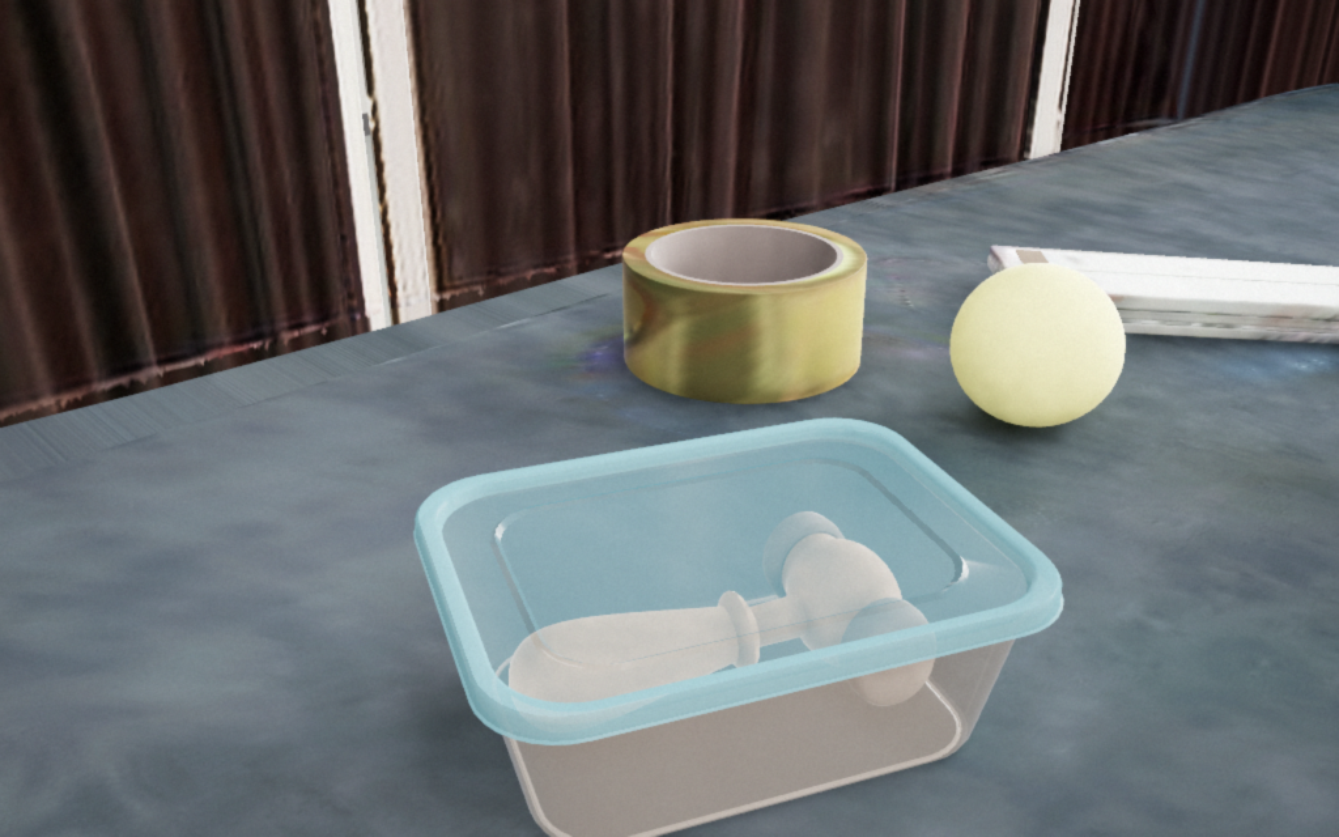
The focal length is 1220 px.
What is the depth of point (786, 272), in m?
0.64
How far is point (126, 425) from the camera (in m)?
0.55
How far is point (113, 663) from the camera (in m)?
0.39
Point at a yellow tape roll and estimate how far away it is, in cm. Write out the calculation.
Position in the image: (685, 302)
Opposite edges: (623, 311), (862, 311)
Size in pixels = 862 - 623 = 239 px
Actual size ≈ 11.3 cm
Distance = focal length × actual size / size in pixels = 1220 × 11.3 / 239 = 57.7 cm
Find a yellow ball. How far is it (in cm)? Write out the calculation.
Position in the image: (1061, 340)
Opposite edges: (950, 344), (1125, 344)
Size in pixels = 1125 - 950 = 175 px
Actual size ≈ 7.2 cm
Distance = focal length × actual size / size in pixels = 1220 × 7.2 / 175 = 50.2 cm
